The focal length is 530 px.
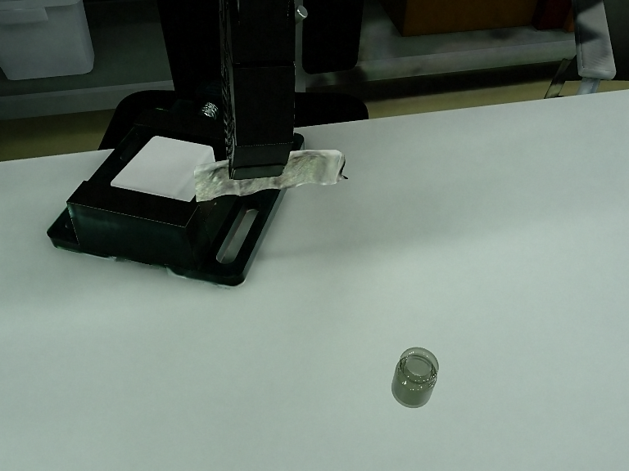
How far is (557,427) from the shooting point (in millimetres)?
275

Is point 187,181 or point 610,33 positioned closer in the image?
point 187,181

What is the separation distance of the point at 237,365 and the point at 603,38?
645 mm

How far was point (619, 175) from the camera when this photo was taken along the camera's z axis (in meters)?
0.409

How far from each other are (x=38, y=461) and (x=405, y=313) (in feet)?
0.689

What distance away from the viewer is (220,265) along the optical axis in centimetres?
33.2

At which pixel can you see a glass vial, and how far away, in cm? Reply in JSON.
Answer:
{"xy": [414, 385], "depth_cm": 26.7}

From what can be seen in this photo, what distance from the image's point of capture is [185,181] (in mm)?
333

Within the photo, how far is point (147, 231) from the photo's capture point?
0.316m

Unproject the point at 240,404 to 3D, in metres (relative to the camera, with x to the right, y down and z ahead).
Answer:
(-0.039, 0.090, 0.281)

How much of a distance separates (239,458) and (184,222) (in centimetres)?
13.1

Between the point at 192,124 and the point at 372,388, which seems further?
the point at 192,124

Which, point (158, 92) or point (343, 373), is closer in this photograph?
point (343, 373)

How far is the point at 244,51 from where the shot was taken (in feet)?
0.659

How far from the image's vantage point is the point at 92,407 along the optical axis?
27.9 cm

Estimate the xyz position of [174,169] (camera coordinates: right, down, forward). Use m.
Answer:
(-0.089, -0.042, 0.339)

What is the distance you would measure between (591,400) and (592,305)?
0.216ft

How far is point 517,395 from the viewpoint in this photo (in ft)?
0.939
